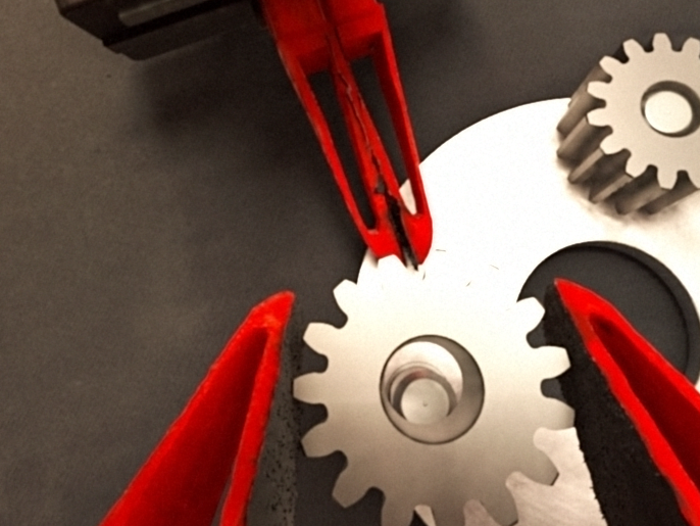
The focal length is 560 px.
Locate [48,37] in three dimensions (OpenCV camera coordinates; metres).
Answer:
(-0.102, -0.077, 0.185)

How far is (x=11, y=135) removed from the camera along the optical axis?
0.180m

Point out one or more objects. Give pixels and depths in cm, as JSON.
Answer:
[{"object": "gear", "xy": [503, 354], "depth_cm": 8.5}]

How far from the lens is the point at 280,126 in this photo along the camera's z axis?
0.175 metres

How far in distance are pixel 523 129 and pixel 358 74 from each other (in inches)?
2.18

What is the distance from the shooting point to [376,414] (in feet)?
0.279

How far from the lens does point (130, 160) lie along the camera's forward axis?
17.6 cm

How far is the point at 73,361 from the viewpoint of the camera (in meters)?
0.168

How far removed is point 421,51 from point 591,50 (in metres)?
0.055

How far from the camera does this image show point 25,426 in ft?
0.543

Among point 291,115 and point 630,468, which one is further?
point 291,115

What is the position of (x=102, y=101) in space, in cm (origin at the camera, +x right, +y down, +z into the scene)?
(-8.1, -5.3, 18.0)

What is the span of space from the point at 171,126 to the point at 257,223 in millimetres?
43

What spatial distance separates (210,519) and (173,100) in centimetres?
13.6

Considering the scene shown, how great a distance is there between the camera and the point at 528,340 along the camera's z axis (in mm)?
161

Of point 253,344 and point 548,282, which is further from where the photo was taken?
point 548,282

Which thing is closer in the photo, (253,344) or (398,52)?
(253,344)

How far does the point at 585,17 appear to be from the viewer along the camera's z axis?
0.574 feet
